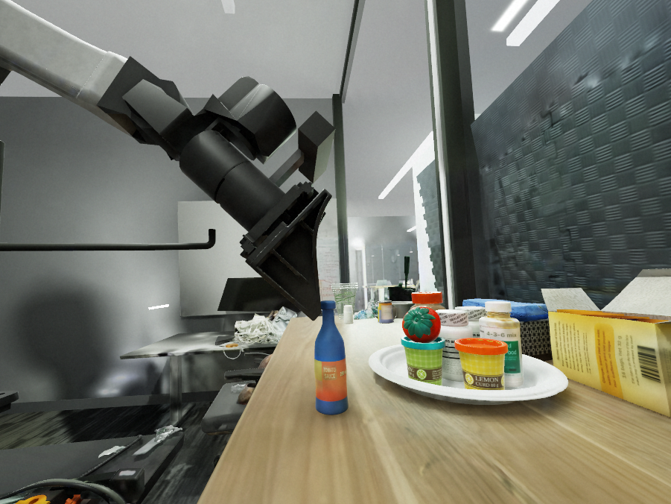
Query: I want to know how far the spot at pixel <411, 317> is from the camera. Reply in plain English.
Result: 12.1 in, roughly.
Query: What distance separates the spot at pixel <448, 133> from the camera? Reply in plain English.
Result: It's about 30.6 in away.
Query: Which has the larger depth value, the spot at pixel <350, 470> or the red strawberry toy at <414, 320>? Reply in plain English.
Result: the red strawberry toy at <414, 320>
Query: From the camera, how far is the blue bottle at <324, 347>? Reply in plain English.
Result: Estimated at 10.0 in.
